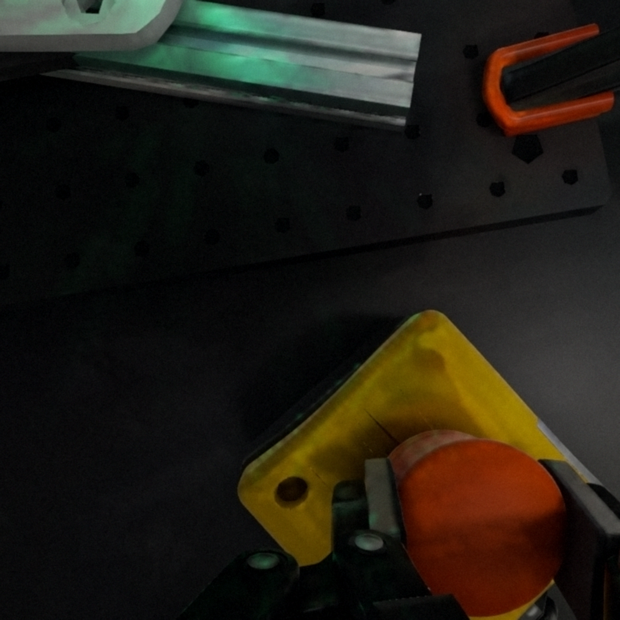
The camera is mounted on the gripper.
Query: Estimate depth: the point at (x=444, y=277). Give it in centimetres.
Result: ~24.9 centimetres.
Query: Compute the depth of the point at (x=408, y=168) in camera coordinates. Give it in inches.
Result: ~9.4 inches.
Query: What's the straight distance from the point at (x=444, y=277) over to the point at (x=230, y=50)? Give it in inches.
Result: ~4.3 inches.
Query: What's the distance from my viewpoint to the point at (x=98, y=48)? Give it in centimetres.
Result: ~22.1 centimetres.
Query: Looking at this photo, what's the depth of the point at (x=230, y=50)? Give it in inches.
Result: ~9.0 inches.
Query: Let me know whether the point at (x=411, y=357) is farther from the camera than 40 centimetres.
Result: No.
